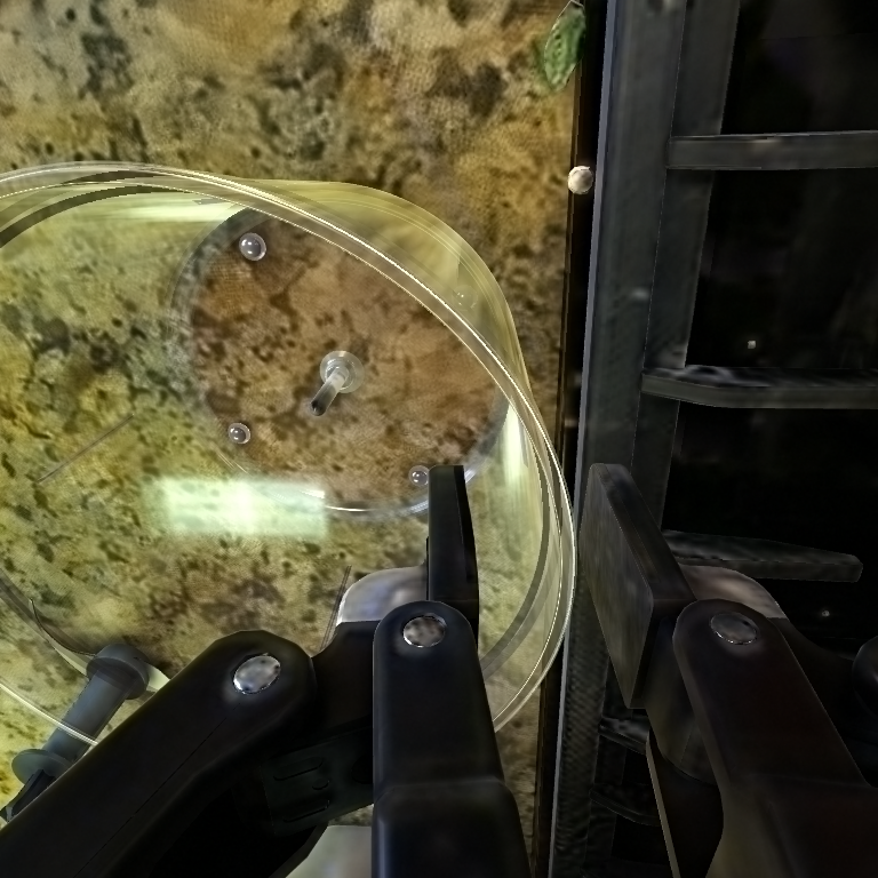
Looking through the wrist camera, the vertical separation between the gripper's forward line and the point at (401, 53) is eight centimetres up.
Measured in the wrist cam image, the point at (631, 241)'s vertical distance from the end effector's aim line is four centimetres up.
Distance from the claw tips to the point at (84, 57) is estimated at eighteen centimetres.
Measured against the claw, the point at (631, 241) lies right.
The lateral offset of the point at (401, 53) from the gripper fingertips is three centimetres left.
